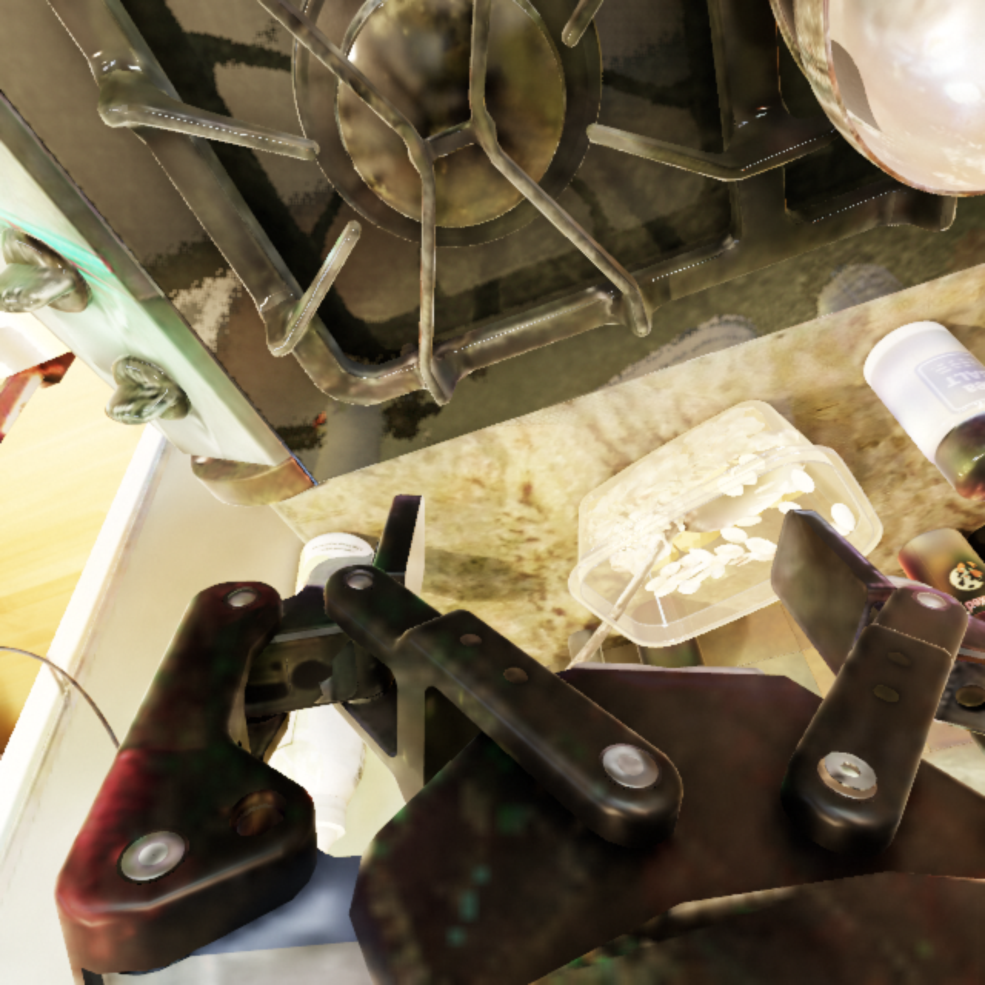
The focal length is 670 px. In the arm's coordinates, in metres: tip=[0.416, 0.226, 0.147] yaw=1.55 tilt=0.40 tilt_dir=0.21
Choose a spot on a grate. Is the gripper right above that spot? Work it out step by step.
Grate: at (137, 88)
Where the gripper would land: (514, 212)
Offset right in the picture ~ -0.140 m
Offset up in the picture ~ 0.055 m
Picture right, in the arm's axes = (cos(yaw), sin(yaw)) = (cos(1.55), sin(1.55)) = (0.021, 1.000)
Picture up, in the arm's axes = (-sin(yaw), cos(yaw)) = (-1.000, 0.021)
Move = offset right * picture right + offset up * picture up = -0.140 * (0.021, 1.000) + 0.055 * (-1.000, 0.021) = (-0.058, -0.139) m
New position = tip + move = (0.416, 0.226) + (-0.058, -0.139) = (0.358, 0.087) m
Distance to move = sqrt((-0.058)**2 + (-0.139)**2) = 0.151 m
Lined up (within 0.02 m)? 0.151 >= 0.02, so no
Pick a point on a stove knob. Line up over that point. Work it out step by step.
Stove knob: at (136, 394)
Where the gripper would land: (514, 212)
Offset right in the picture ~ -0.207 m
Offset up in the picture ~ -0.112 m
Picture right, in the arm's axes = (cos(yaw), sin(yaw)) = (cos(1.55), sin(1.55)) = (0.021, 1.000)
Picture up, in the arm's axes = (-sin(yaw), cos(yaw)) = (-1.000, 0.021)
Move = offset right * picture right + offset up * picture up = -0.207 * (0.021, 1.000) + (-0.112) * (-1.000, 0.021) = (0.108, -0.209) m
New position = tip + move = (0.416, 0.226) + (0.108, -0.209) = (0.524, 0.017) m
Distance to move = sqrt(0.108**2 + (-0.209)**2) = 0.235 m
Lined up already (within 0.02 m)? 0.235 >= 0.02, so no
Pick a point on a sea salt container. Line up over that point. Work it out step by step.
Sea salt container: at (918, 360)
Where the gripper would land: (514, 212)
Offset right in the picture ~ 0.224 m
Offset up in the picture ~ -0.067 m
Picture right, in the arm's axes = (cos(yaw), sin(yaw)) = (cos(1.55), sin(1.55)) = (0.021, 1.000)
Picture up, in the arm's axes = (-sin(yaw), cos(yaw)) = (-1.000, 0.021)
Move = offset right * picture right + offset up * picture up = 0.224 * (0.021, 1.000) + (-0.067) * (-1.000, 0.021) = (0.072, 0.223) m
New position = tip + move = (0.416, 0.226) + (0.072, 0.223) = (0.488, 0.449) m
Distance to move = sqrt(0.072**2 + 0.223**2) = 0.234 m
Lined up already (within 0.02 m)? 0.234 >= 0.02, so no
